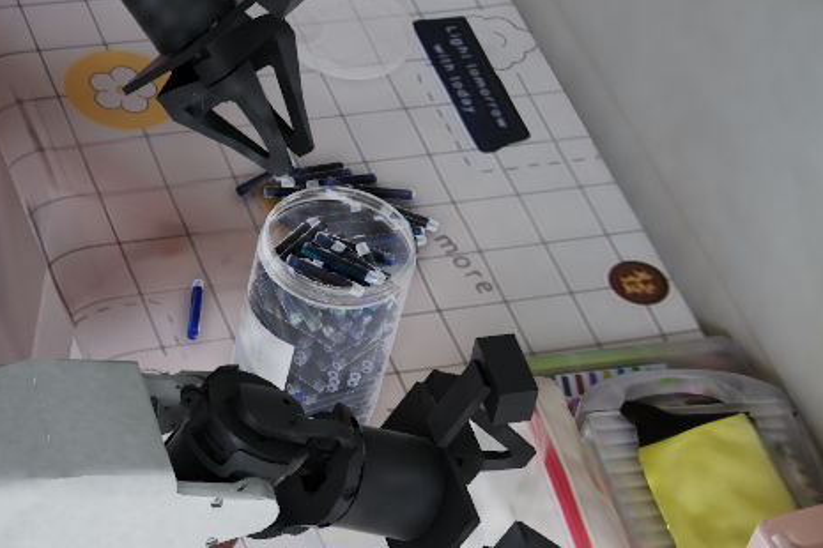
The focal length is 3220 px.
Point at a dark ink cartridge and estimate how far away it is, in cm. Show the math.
Position in the image: (312, 253)
Edges: (302, 247), (378, 280)
Apparent size = sqrt((378 - 302)^2 + (280 - 247)^2) = 83 px
Actual size ≈ 5.1 cm
Distance = focal length * actual size / apparent size = 3220 * 5.1 / 83 = 197.9 cm
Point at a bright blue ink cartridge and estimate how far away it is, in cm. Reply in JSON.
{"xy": [193, 308], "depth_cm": 210.7}
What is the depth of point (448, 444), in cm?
174.1
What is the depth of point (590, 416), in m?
2.05
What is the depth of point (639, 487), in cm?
201.3
